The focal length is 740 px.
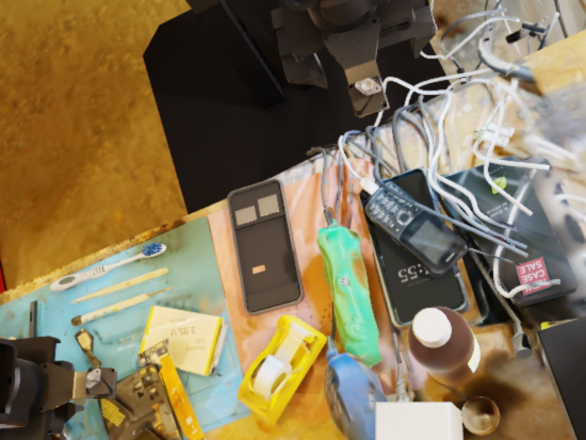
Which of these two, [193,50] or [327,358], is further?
[193,50]

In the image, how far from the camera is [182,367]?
81.8cm

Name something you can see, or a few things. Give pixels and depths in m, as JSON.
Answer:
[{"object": "small glass dish", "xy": [475, 408], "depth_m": 0.711}, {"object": "black keypad phone", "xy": [417, 234], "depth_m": 0.758}]

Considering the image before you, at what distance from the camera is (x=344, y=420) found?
69.5cm

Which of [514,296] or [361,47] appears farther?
[514,296]

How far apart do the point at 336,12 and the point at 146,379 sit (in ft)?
1.552

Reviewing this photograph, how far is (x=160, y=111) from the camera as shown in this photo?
66.23 inches

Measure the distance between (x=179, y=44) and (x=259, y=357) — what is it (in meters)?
1.136

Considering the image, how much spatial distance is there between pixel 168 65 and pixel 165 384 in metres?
1.059

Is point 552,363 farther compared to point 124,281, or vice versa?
point 124,281

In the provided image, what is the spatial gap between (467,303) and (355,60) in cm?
28.6

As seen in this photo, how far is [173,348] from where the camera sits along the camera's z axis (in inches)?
32.64

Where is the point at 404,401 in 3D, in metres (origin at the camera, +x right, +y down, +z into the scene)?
(0.106, 0.172, 0.700)

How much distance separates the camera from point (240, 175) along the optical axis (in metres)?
1.563

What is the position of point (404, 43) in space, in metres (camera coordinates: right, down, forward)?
(0.233, -0.370, 1.545)

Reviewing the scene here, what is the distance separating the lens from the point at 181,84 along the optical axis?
168.8 cm

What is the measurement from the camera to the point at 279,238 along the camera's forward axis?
83.6 cm

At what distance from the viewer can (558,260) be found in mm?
719
